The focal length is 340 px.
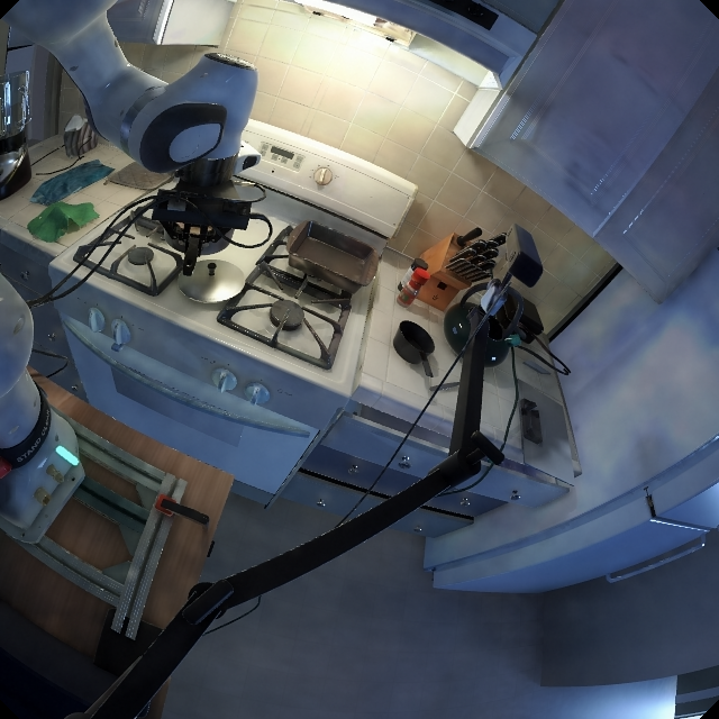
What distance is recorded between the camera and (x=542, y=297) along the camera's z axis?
114.4 centimetres

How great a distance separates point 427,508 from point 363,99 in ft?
4.49

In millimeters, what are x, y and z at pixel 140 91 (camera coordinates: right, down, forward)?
(-230, -282, 227)

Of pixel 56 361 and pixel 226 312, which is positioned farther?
pixel 56 361

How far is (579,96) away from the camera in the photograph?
1.444ft

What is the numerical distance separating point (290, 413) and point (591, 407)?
894 mm

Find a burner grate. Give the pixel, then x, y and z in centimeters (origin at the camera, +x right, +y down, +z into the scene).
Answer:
(223, 316), at (-27.3, -8.6, 64.1)

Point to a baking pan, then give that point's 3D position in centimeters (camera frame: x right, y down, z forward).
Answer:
(344, 261), at (-4.2, -27.4, 92.2)

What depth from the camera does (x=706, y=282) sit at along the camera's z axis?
0.57 meters

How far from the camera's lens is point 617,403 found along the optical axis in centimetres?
79.6

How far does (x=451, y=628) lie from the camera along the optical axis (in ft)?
3.99

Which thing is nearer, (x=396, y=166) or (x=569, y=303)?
(x=396, y=166)

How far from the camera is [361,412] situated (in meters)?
0.78

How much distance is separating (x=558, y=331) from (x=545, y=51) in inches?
41.45

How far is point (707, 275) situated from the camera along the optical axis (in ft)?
1.86

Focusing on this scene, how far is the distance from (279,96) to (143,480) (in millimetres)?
1038

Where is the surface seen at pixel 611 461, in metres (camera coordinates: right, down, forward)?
(0.703, 0.283, 0.740)

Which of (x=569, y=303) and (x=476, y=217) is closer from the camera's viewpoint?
(x=476, y=217)

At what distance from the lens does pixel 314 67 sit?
2.341 ft
